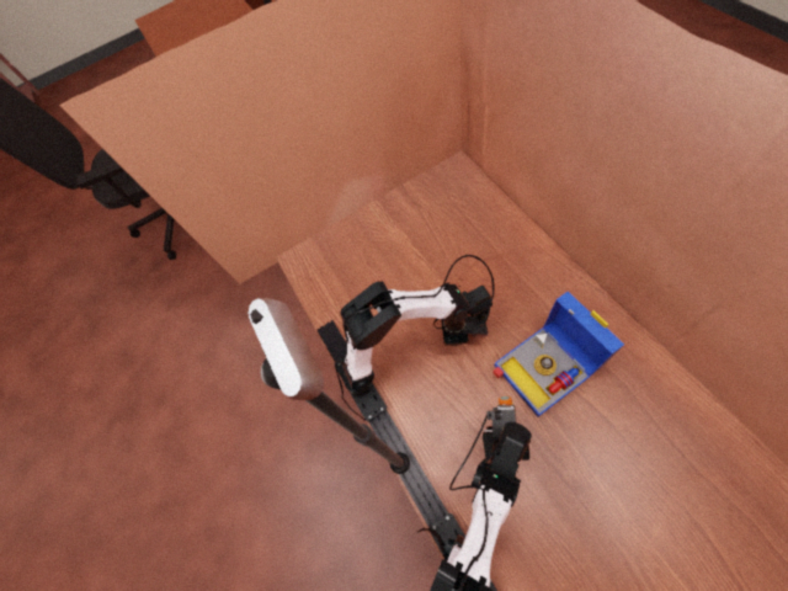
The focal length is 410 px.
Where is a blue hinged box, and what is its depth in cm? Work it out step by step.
Position in the image: (565, 323)
Endpoints: (518, 394), (598, 314)
Apparent size = √((598 − 518)² + (394 − 314)²) = 113 px
Physical size ≈ 30.2 cm
Depth = focal length × physical size / apparent size = 410 × 30.2 / 113 = 109.6 cm
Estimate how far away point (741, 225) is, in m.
0.765
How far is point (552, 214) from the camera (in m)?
1.290
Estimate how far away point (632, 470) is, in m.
1.032
